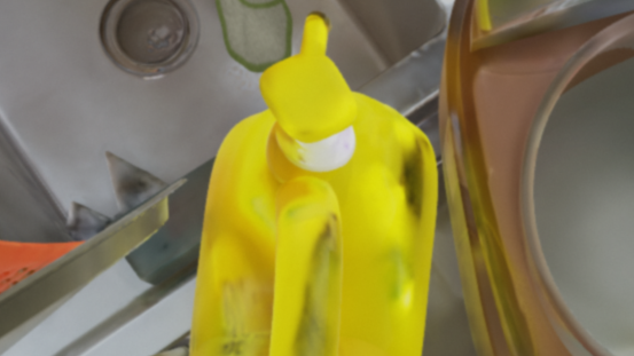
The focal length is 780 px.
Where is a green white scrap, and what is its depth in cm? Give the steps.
Position in the image: (257, 23)
Edges: (222, 29), (290, 12)
Apparent span = √((290 − 222)² + (29 − 12)²) = 70 px
Actual span ≈ 8.1 cm
Depth = focal length × actual span ÷ apparent span = 780 × 8.1 ÷ 70 = 90.3 cm
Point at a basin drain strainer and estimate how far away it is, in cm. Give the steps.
Position in the image: (159, 32)
Edges: (111, 29), (186, 29)
Apparent span = 186 − 111 = 75 px
Actual span ≈ 8.7 cm
Depth = focal length × actual span ÷ apparent span = 780 × 8.7 ÷ 75 = 90.5 cm
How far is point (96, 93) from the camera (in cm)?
88.2
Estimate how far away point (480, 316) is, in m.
0.48
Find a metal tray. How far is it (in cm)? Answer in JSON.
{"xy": [24, 308], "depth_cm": 25.9}
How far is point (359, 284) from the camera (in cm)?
36.0
